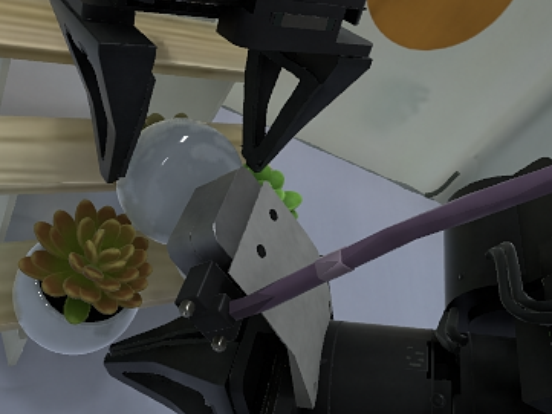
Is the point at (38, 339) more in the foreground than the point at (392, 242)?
no

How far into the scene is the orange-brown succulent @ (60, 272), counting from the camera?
The orange-brown succulent @ (60, 272) is at a depth of 25.1 cm.

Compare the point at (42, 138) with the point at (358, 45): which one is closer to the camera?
For the point at (42, 138) versus the point at (358, 45), closer to the camera is the point at (358, 45).

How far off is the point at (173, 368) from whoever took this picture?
Seen from the camera, the point at (173, 368) lies at a depth of 22.7 cm.

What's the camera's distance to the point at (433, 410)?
The point at (433, 410) sits 20.2 cm from the camera.

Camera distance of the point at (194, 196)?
Measured from the camera, the point at (194, 196) is 21.0 cm away.

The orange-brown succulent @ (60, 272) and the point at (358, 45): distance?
A string stretched from the orange-brown succulent @ (60, 272) to the point at (358, 45) would measure 17.0 cm.

